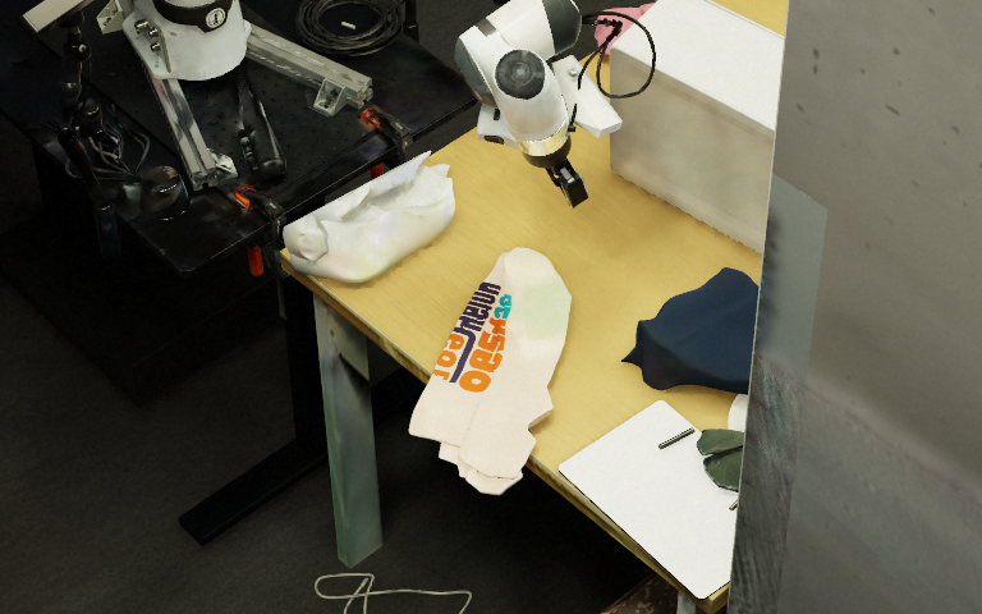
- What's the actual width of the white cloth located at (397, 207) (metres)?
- 0.13 meters
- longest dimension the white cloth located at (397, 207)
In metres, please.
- 0.28 meters
